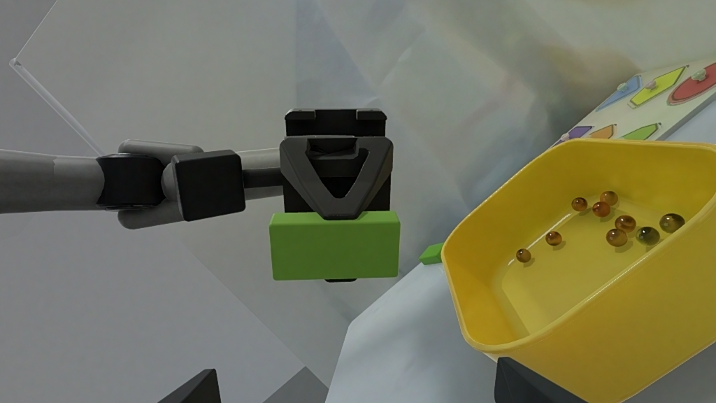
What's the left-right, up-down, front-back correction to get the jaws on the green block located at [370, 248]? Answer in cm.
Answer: right by 0.8 centimeters, up by 0.6 centimeters, forward by 7.4 centimeters
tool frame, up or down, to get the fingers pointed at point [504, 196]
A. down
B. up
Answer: A.
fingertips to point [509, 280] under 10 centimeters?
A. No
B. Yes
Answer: A.
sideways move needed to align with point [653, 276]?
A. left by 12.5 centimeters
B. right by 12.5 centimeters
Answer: B.
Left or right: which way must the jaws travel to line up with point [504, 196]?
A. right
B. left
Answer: A.
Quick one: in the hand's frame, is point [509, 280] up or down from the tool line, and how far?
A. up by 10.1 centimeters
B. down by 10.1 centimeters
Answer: B.
